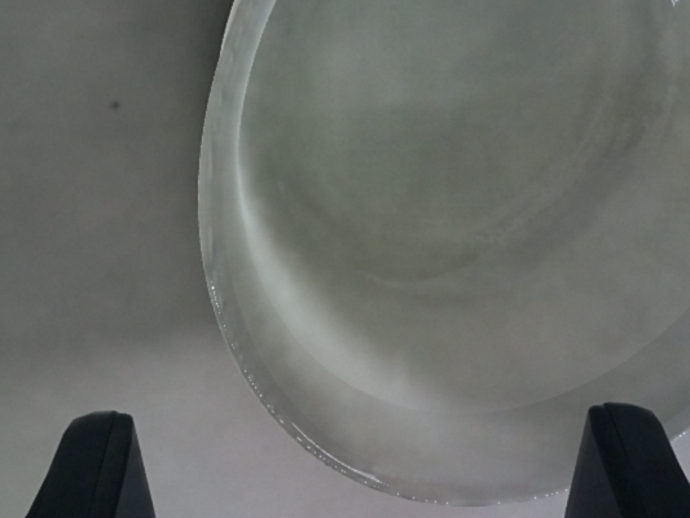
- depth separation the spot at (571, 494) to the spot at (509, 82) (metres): 0.099
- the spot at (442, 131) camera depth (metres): 0.207
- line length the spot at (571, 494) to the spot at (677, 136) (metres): 0.126
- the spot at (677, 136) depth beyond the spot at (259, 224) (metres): 0.031
